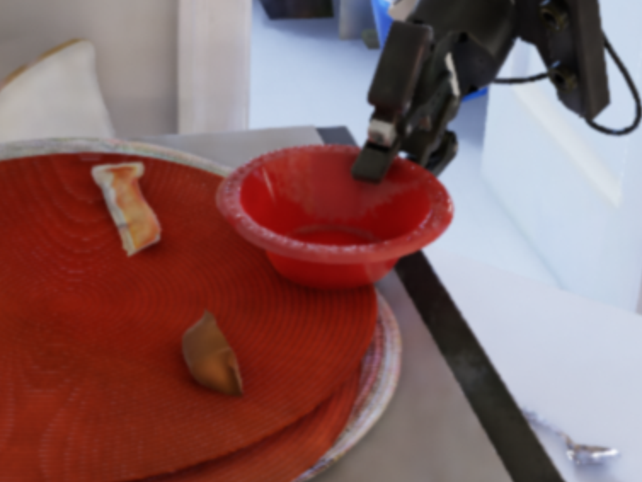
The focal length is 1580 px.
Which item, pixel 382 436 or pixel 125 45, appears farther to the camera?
pixel 125 45

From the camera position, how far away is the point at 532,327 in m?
1.55

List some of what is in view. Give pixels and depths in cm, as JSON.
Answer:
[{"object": "round place mat", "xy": [373, 356], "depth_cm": 95.2}, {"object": "red bowl", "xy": [309, 232], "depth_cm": 106.7}, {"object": "brown scrap", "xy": [217, 360], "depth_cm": 90.2}, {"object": "orange sachet", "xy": [128, 220], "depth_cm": 105.7}, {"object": "silver spoon", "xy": [581, 452], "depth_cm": 138.1}]

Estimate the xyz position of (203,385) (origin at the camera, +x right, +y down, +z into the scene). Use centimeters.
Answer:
(-6.7, 8.3, 91.0)

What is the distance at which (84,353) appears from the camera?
0.94 meters

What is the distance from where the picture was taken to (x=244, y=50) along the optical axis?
207.7cm

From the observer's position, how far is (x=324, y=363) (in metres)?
0.93

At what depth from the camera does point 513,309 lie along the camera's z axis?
5.195 ft

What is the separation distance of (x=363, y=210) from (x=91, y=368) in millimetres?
235

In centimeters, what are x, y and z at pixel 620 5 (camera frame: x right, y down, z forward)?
(50.4, -39.6, 264.1)

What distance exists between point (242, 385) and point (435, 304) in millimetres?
174

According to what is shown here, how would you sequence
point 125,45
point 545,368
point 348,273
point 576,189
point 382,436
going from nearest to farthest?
point 382,436, point 348,273, point 545,368, point 125,45, point 576,189

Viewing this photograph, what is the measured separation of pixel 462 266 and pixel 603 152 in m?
1.18

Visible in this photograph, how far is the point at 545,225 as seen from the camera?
3014mm

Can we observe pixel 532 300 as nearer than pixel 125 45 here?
Yes

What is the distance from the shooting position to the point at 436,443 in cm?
89.5

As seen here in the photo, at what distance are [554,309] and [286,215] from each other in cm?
59.1

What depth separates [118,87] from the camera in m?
2.08
